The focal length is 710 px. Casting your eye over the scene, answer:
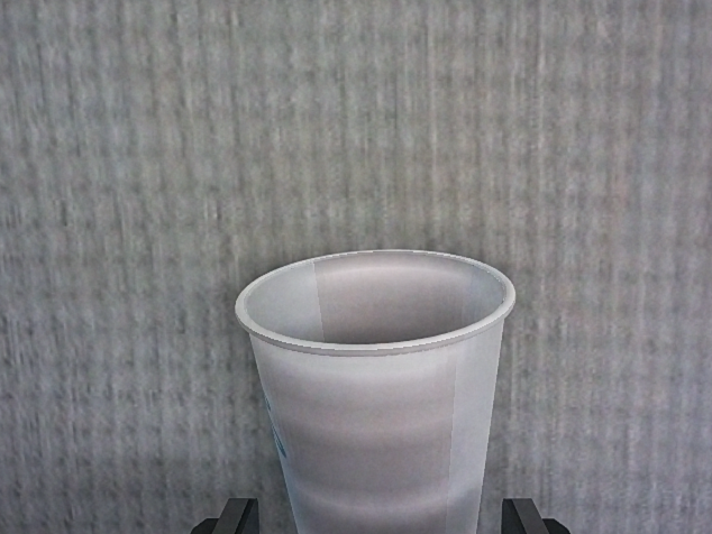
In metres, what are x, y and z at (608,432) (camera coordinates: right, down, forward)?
(0.084, 0.055, 0.235)

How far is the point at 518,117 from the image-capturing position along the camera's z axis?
8.48 inches

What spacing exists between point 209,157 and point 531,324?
4.50 inches

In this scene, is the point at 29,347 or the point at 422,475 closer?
the point at 422,475

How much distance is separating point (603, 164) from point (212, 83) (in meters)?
0.12

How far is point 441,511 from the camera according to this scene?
0.18 metres

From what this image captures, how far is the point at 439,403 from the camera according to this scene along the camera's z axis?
168 mm

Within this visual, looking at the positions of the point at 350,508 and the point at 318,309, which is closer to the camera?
the point at 350,508

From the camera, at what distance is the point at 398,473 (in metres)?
0.17

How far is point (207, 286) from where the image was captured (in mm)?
229

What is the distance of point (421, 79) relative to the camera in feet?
0.70

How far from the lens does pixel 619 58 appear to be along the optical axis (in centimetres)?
21.1

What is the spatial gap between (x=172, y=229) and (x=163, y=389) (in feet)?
0.17

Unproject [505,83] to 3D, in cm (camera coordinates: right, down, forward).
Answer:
(4.5, -5.5, 21.4)

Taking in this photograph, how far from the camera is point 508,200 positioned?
220 mm

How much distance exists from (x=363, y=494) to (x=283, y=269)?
7.0cm

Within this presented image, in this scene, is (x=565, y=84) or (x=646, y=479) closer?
(x=565, y=84)

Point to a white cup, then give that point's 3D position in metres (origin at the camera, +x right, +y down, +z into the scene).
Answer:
(411,436), at (0.013, 0.040, 0.169)
